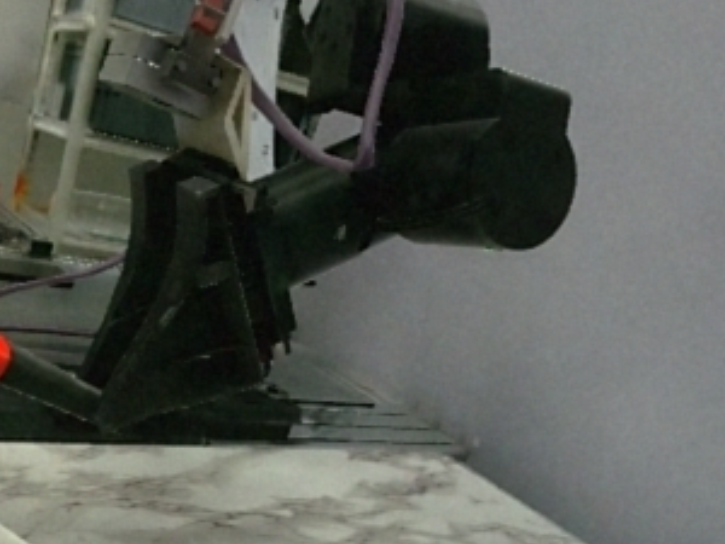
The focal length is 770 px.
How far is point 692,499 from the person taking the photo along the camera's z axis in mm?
605

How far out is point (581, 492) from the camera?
0.660 m

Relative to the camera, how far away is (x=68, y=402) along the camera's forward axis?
12.64 inches

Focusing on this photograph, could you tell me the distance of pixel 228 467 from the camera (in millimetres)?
514

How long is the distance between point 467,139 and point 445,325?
46.6 centimetres

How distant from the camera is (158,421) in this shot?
0.527 m

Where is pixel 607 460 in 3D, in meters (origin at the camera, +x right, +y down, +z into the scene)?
(0.179, 0.148, 0.651)

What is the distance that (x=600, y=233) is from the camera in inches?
27.20

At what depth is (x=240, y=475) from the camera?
0.509m

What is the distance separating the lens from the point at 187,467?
0.492 meters

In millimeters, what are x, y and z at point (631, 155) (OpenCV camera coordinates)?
(200, -89, 686)

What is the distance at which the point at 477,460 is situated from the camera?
2.385 ft

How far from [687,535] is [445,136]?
403mm

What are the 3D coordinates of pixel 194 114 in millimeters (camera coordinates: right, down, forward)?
(-75, -68, 331)
